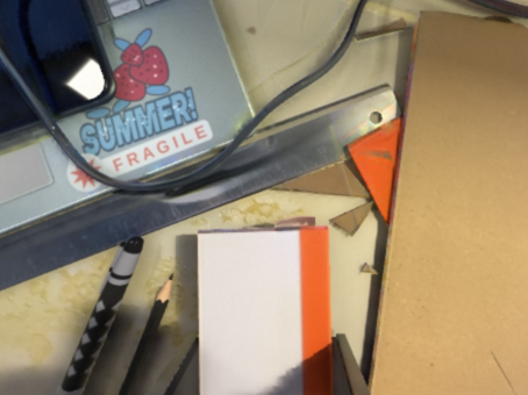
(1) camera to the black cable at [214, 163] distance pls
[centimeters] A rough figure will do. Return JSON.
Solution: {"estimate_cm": 12}
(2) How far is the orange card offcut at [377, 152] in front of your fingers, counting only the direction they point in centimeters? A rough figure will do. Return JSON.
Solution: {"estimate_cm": 2}
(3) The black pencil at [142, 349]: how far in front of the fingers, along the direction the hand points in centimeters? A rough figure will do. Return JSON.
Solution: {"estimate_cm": 2}
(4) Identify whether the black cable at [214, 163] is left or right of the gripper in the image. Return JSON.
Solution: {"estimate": "left"}
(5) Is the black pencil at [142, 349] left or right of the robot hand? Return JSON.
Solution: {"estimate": "left"}
